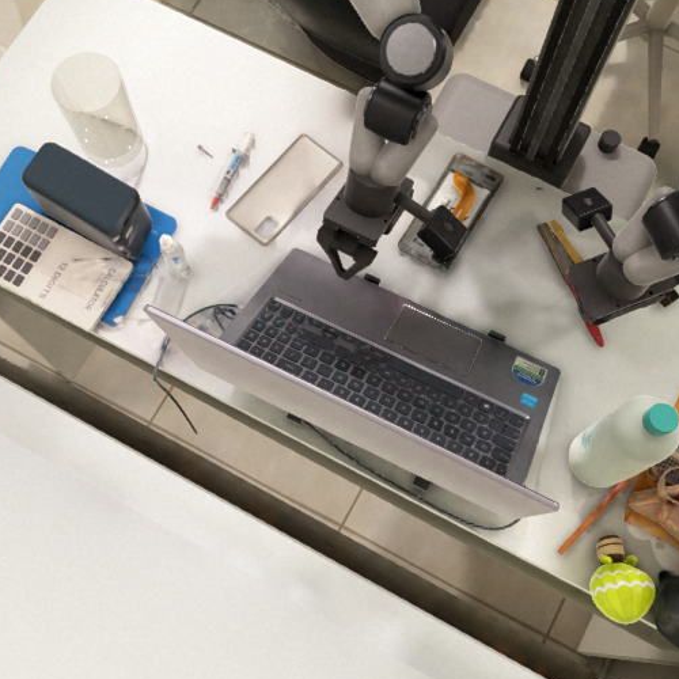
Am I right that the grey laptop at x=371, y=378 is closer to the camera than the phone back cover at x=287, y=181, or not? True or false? true
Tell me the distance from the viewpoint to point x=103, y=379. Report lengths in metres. 1.765
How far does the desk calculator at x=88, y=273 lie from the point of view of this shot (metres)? 1.038
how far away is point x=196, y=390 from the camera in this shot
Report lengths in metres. 1.246
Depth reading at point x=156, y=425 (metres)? 1.734
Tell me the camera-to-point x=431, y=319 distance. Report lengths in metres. 1.020
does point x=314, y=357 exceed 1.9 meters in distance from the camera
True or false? false
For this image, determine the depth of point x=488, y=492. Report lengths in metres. 0.715
